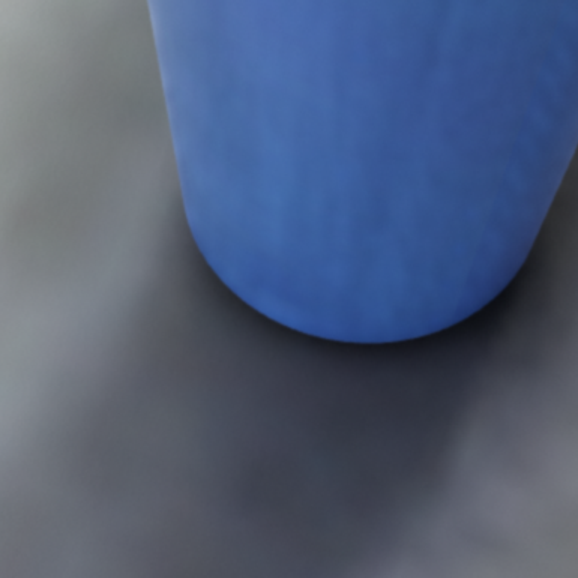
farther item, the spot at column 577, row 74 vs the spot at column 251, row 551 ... The spot at column 251, row 551
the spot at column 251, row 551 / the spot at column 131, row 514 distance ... 1.9 cm
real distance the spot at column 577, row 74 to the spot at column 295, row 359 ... 7.9 cm
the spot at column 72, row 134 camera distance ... 33.7 cm
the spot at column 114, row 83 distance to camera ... 34.3 cm
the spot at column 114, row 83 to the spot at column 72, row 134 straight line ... 1.2 cm
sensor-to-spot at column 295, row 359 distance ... 31.8 cm
